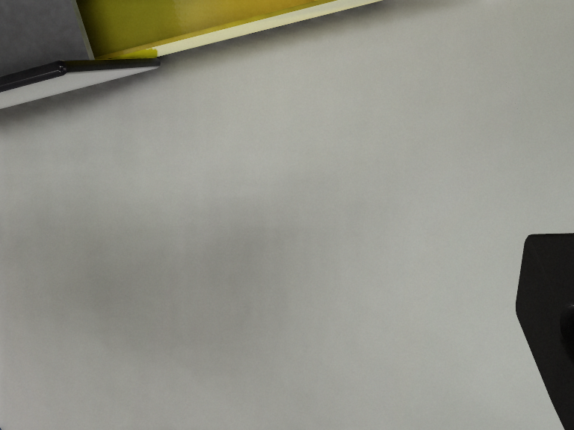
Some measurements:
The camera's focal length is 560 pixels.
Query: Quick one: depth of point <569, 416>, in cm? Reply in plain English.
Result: Point <569, 416> lies at roughly 7.7 cm from the camera.
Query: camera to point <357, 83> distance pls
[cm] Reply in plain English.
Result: Relative to the camera, point <357, 83> sits at a depth of 22.7 cm.
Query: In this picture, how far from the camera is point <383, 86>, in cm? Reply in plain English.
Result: From the lens, point <383, 86> is about 22.6 cm away.
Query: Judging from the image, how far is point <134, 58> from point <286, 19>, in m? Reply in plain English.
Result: The distance of point <134, 58> from point <286, 19> is about 0.059 m.
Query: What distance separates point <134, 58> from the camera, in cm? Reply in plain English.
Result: Seen from the camera, point <134, 58> lies at a depth of 21.1 cm.
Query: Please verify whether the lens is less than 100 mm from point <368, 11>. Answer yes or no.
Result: No
